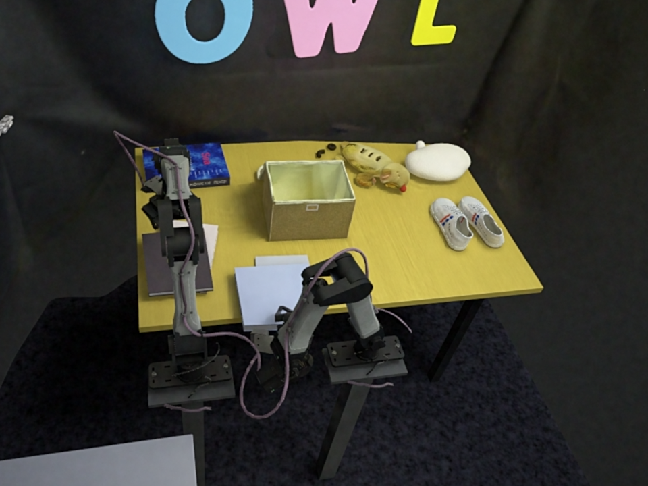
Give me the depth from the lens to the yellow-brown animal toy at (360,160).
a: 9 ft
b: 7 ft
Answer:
b
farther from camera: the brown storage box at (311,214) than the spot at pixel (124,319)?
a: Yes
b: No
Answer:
b
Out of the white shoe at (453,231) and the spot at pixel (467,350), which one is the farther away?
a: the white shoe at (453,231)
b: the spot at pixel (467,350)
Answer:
b
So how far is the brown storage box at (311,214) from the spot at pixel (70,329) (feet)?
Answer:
4 ft.
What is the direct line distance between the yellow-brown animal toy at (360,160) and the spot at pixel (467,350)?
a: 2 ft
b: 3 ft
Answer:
b
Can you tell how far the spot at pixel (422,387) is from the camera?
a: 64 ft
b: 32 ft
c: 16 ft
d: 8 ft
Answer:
d
